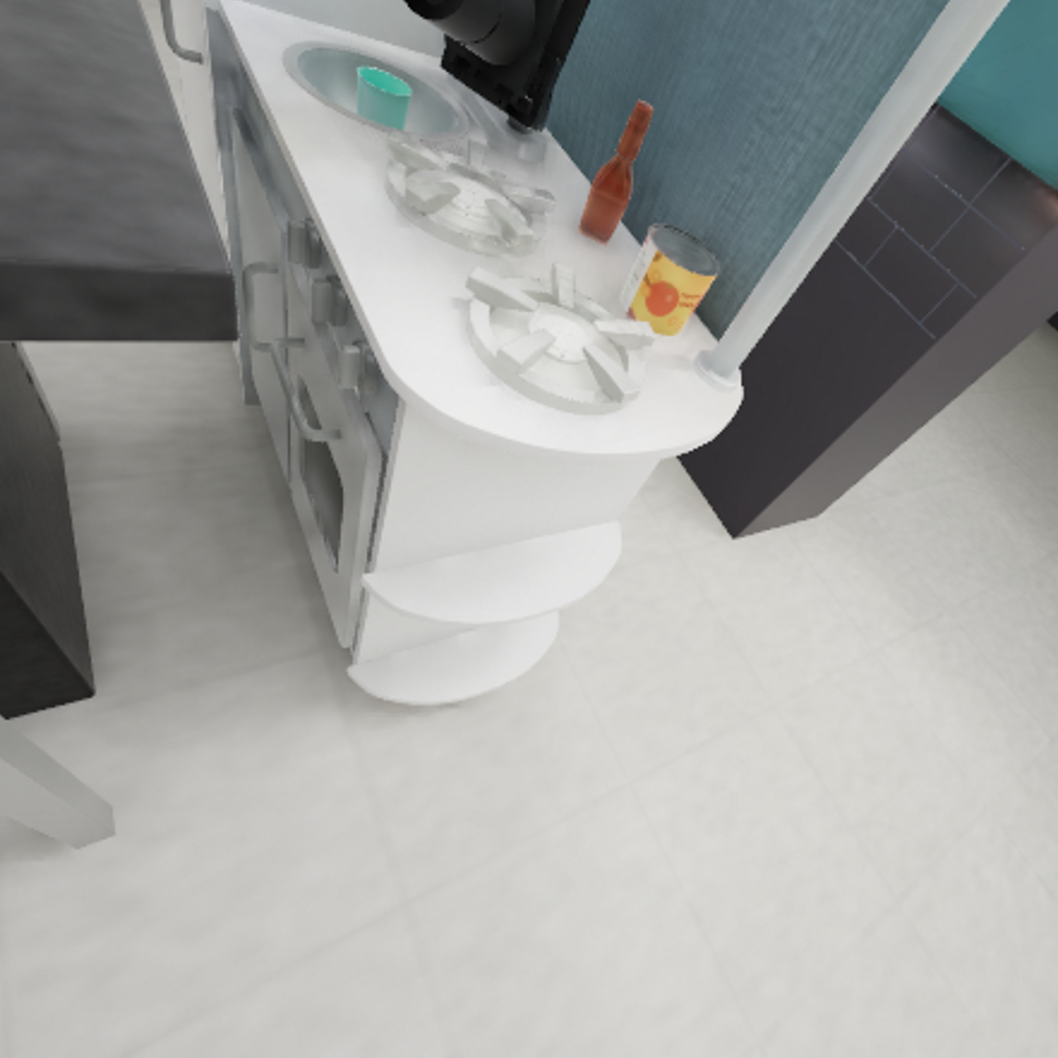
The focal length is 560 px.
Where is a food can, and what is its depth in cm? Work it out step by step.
Position in the image: (670, 293)
Edge pixels: (635, 261), (700, 300)
Apparent span = √((700 − 635)² + (300 − 261)²) = 76 px
Physical span ≈ 5.8 cm
Distance from the camera = focal length × physical span / apparent span = 560 × 5.8 / 76 = 42.7 cm
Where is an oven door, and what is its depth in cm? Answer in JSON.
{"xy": [339, 418], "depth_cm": 44.5}
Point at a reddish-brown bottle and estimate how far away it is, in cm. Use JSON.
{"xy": [598, 214], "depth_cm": 48.7}
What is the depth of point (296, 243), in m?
0.43
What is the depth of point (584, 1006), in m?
0.60
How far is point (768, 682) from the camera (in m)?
0.95
